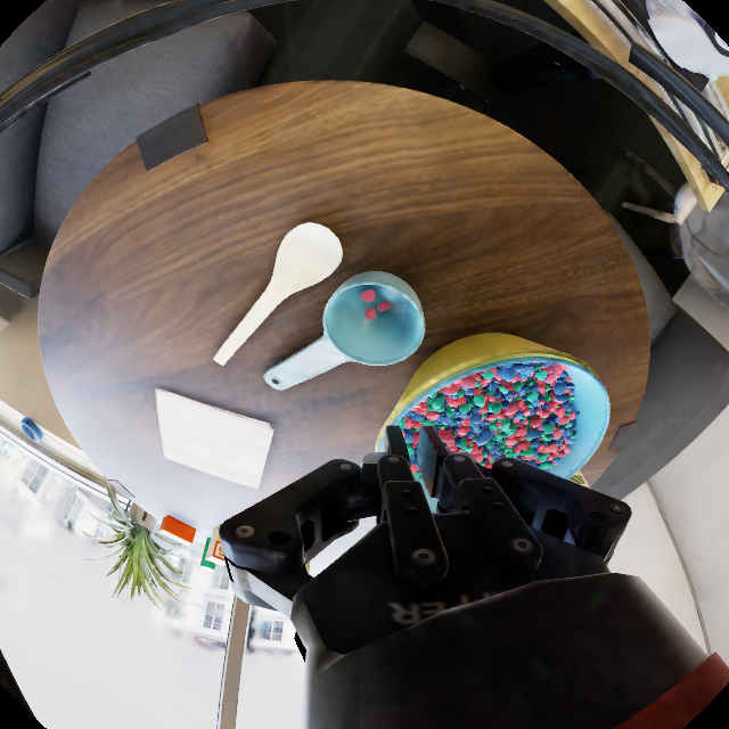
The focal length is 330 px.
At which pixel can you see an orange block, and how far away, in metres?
[175,525], 0.461 metres

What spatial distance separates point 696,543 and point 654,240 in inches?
55.90

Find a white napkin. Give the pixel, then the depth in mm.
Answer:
[191,423], 301 mm

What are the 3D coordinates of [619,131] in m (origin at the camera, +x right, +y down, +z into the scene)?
(1.040, -0.952, 0.837)

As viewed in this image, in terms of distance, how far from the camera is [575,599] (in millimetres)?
30

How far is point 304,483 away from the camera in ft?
0.34

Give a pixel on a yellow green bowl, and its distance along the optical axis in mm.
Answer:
[498,345], 185 mm

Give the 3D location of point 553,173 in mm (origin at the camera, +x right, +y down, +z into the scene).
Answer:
(119, -120, 162)

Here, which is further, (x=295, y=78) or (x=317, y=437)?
(x=295, y=78)

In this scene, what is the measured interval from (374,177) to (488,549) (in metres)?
0.19

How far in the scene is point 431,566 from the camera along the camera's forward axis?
62 mm

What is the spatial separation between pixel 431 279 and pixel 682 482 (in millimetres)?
1716

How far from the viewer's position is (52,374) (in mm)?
272

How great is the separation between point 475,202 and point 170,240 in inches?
8.00

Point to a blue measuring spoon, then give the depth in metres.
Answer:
(379,346), 0.226 metres

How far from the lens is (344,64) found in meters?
0.80

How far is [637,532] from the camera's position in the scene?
108.7 cm

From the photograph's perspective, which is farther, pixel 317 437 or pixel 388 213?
pixel 317 437

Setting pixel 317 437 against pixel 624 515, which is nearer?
pixel 624 515

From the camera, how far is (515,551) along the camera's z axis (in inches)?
2.53

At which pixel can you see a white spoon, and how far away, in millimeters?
(297,255), 201 millimeters

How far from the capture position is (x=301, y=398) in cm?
28.1
